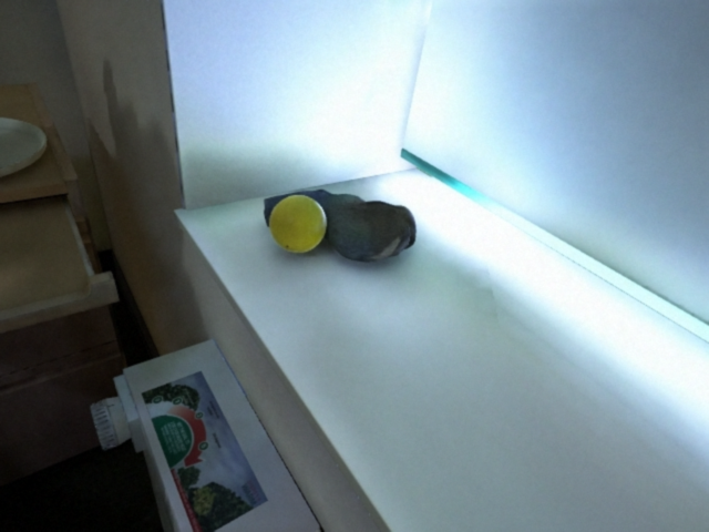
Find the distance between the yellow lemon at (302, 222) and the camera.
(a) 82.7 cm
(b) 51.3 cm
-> b
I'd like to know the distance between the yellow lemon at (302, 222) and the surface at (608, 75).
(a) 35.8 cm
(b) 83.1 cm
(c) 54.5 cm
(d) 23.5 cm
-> a
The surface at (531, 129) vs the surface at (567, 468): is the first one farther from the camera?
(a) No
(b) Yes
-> b
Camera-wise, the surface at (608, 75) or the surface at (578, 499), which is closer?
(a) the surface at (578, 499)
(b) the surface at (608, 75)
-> a
